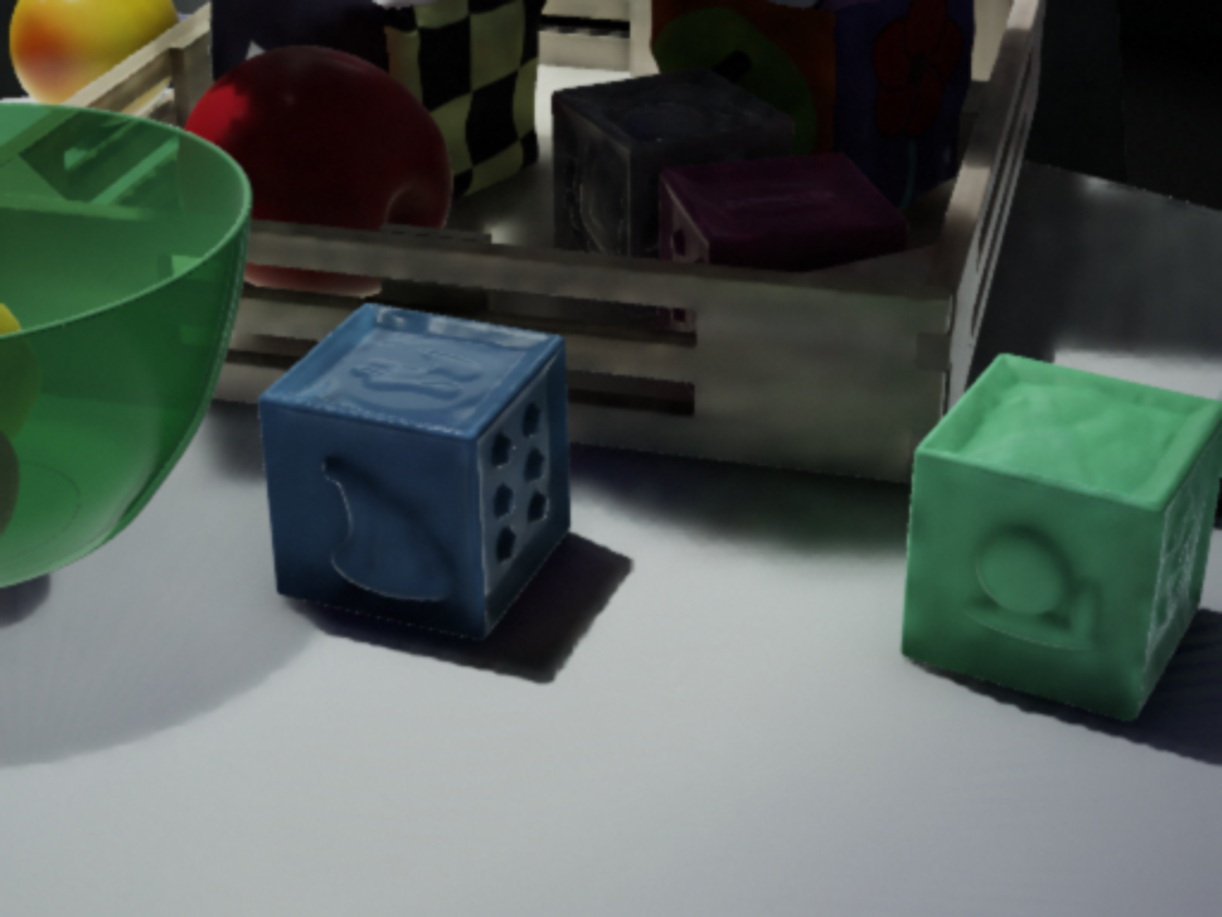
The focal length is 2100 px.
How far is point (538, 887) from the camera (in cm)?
40.4
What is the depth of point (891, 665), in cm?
46.8
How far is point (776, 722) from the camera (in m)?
0.450
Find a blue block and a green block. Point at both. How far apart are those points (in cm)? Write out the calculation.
Blue block: at (447, 471), depth ≈ 46.0 cm
Green block: at (1060, 576), depth ≈ 44.1 cm
Difference in the image plane ≈ 13.2 cm
Depth difference = 46.0 - 44.1 = 1.9 cm
Distance = sqrt(difference in the image plane^2 + depth difference^2) = sqrt(13.2^2 + 1.9^2) = 13.3 cm
